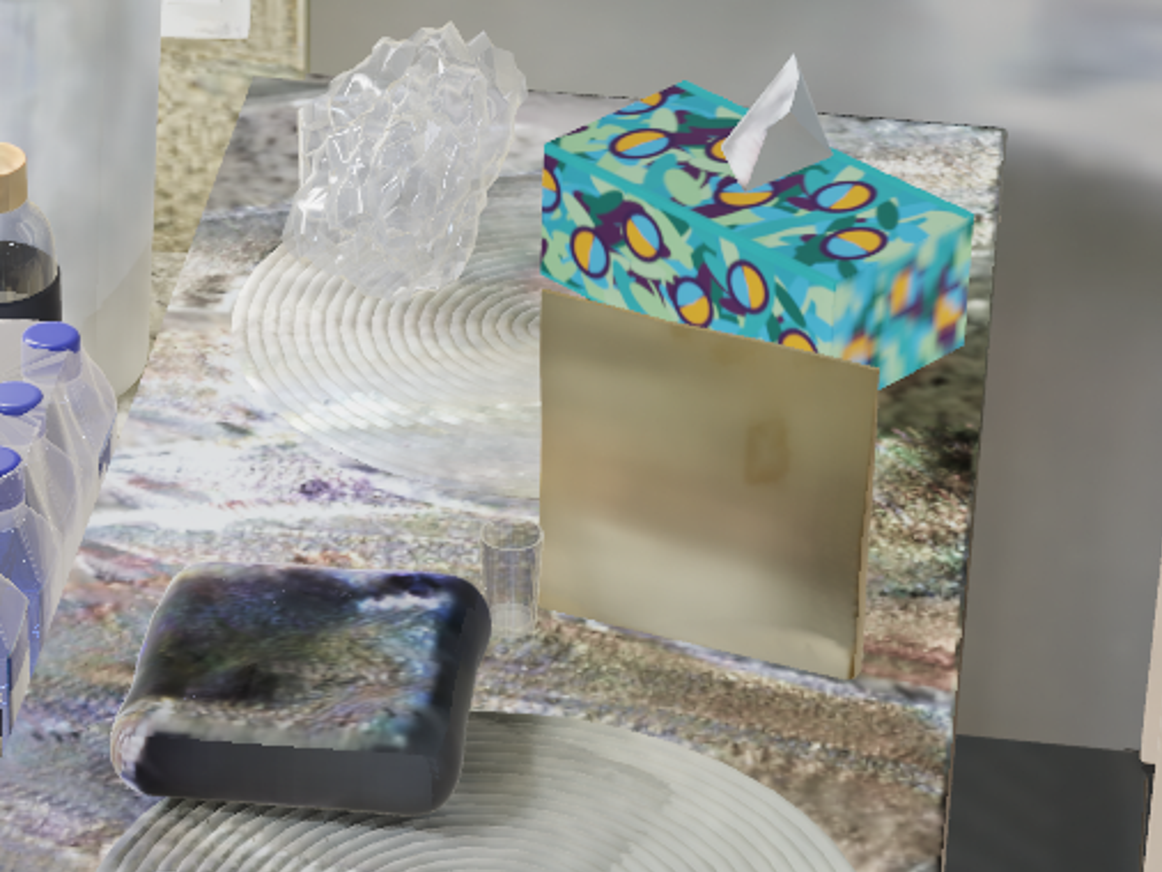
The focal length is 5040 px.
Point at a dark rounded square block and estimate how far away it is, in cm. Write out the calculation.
Position in the image: (368, 691)
Opposite edges: (135, 671), (472, 698)
Size in the image = sqrt((472 - 135)**2 + (698 - 671)**2) = 338 px
True size ~ 16.0 cm
Depth = focal length * true size / size in the image = 5040 * 16.0 / 338 = 238.6 cm
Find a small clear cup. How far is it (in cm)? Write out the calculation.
Position in the image: (510, 538)
Opposite edges: (512, 516), (512, 637)
Size in the image = 637 - 516 = 121 px
True size ~ 6.0 cm
Depth = focal length * true size / size in the image = 5040 * 6.0 / 121 = 249.9 cm
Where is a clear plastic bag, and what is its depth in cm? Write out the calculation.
Position in the image: (386, 175)
Opposite edges: (348, 282), (443, 25)
Size in the image = sqrt((443 - 348)**2 + (282 - 25)**2) = 274 px
True size ~ 15.8 cm
Depth = focal length * true size / size in the image = 5040 * 15.8 / 274 = 290.6 cm
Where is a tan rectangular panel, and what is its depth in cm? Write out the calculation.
Position in the image: (731, 444)
Opposite edges: (540, 448), (869, 525)
Size in the image = sqrt((869 - 540)**2 + (525 - 448)**2) = 338 px
True size ~ 17.1 cm
Depth = focal length * true size / size in the image = 5040 * 17.1 / 338 = 255.0 cm
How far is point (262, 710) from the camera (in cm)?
236.5
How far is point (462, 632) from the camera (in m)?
2.433
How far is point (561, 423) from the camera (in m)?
2.467
